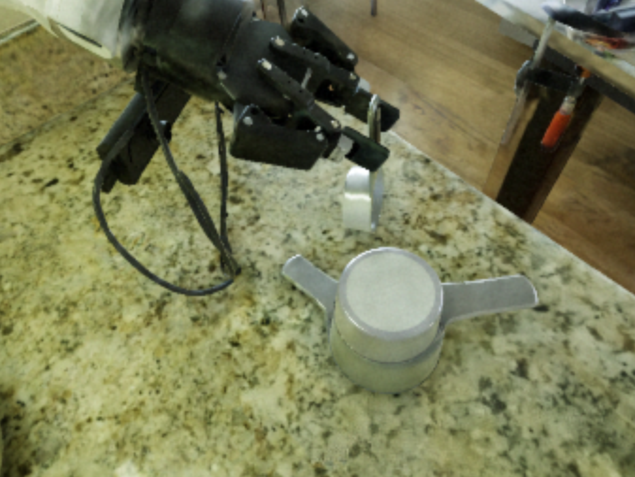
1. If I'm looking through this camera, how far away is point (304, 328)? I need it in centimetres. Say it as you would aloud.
Thirty-five centimetres
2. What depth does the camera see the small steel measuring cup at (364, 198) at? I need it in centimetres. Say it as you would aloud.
Thirty-five centimetres
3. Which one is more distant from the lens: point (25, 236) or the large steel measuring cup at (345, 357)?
Point (25, 236)
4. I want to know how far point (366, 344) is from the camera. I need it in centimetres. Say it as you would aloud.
Twenty-seven centimetres
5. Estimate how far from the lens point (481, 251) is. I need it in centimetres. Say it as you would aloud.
Thirty-eight centimetres
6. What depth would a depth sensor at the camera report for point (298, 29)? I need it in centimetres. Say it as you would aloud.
Thirty-two centimetres
